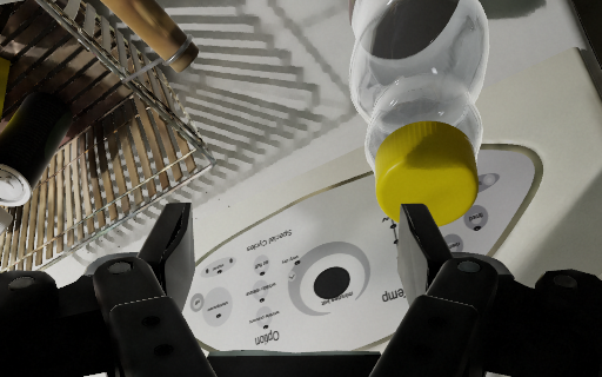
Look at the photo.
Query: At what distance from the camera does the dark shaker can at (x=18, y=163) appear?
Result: I'd say 17.9in.
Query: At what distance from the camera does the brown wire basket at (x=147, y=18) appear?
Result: I'd say 12.6in.
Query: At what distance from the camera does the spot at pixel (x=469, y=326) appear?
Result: I'd say 4.2in.
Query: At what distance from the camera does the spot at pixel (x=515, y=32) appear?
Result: I'd say 17.7in.
